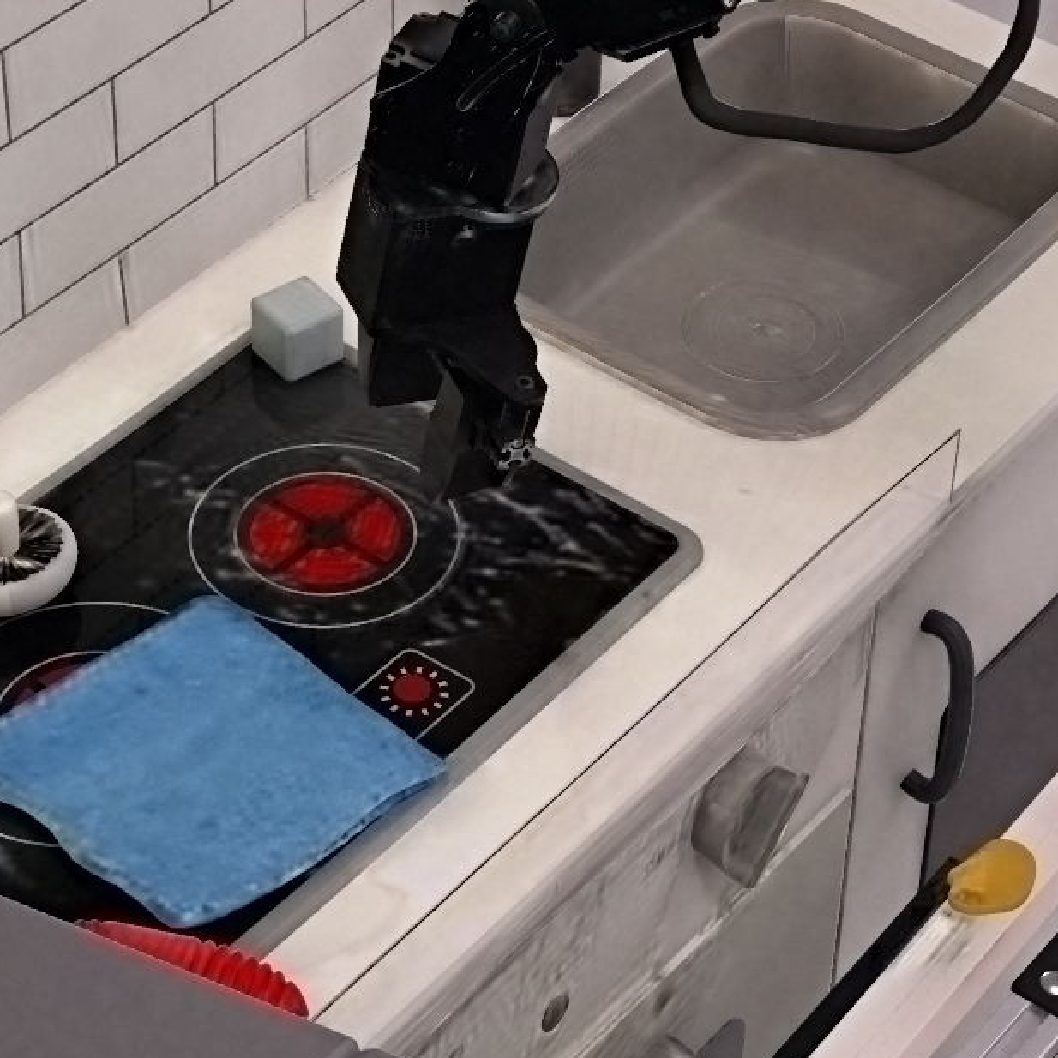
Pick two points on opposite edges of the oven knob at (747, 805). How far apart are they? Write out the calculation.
True span ≈ 4.0 cm
Edge pixels: (718, 867), (770, 758)
Span in pixels = √((770 - 718)² + (867 - 758)²) = 121 px
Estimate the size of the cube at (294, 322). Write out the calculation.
True span ≈ 3.2 cm
Edge pixels: (278, 286), (316, 370)
Span in pixels = √((316 - 278)² + (370 - 286)²) = 92 px
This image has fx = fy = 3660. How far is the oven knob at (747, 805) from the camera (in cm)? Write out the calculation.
Depth = focal length · true span / span in pixels = 3660 · 4.0 / 121 = 121.0 cm
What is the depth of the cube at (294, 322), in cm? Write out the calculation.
Depth = focal length · true span / span in pixels = 3660 · 3.2 / 92 = 127.3 cm
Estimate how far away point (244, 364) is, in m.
1.295
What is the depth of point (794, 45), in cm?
148.8
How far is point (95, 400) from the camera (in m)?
1.284
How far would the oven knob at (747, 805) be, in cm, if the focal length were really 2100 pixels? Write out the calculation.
Depth = focal length · true span / span in pixels = 2100 · 4.0 / 121 = 69.4 cm
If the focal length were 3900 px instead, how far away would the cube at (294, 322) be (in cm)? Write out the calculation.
Depth = focal length · true span / span in pixels = 3900 · 3.2 / 92 = 135.7 cm
